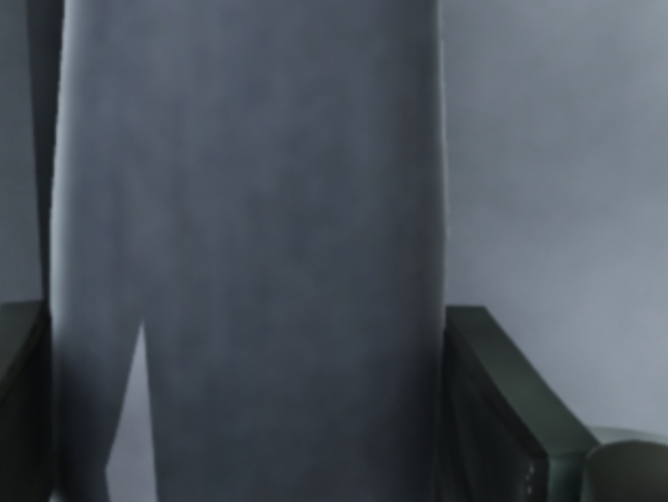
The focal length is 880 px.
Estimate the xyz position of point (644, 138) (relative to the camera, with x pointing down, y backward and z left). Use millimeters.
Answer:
(-20, -159, -53)

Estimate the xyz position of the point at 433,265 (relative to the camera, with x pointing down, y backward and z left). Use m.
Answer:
(0.001, -0.094, -0.010)

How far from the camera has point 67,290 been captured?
87mm

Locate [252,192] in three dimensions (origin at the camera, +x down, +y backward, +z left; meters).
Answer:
(-0.005, -0.081, 0.008)

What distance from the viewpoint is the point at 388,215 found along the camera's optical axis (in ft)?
0.29

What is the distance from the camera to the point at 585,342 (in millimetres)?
171

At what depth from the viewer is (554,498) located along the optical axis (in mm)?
75

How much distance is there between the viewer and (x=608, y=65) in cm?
15.7

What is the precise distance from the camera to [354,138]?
0.278 feet

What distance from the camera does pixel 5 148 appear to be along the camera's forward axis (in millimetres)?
179

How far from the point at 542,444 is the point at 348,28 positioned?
0.132 feet

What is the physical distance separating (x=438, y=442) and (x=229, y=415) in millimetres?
27

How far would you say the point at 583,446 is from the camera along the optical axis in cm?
7.5

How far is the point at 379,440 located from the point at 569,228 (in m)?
0.08

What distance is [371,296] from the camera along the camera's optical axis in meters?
0.09
